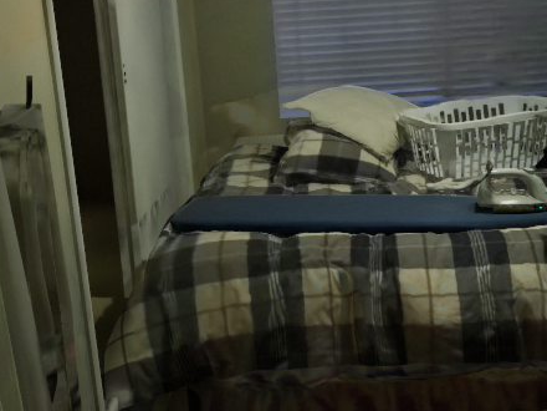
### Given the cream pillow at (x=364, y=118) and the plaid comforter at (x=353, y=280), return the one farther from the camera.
The cream pillow.

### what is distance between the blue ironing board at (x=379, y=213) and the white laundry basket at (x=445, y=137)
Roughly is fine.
Around 0.6 m.

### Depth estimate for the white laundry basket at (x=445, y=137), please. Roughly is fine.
Around 2.9 m.

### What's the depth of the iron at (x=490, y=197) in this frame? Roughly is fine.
Around 2.4 m.

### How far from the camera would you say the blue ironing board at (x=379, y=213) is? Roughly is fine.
Around 2.5 m.

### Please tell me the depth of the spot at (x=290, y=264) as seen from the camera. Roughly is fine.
Around 2.3 m.

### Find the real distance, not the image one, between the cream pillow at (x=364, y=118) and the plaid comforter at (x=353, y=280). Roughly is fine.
Around 1.0 m.

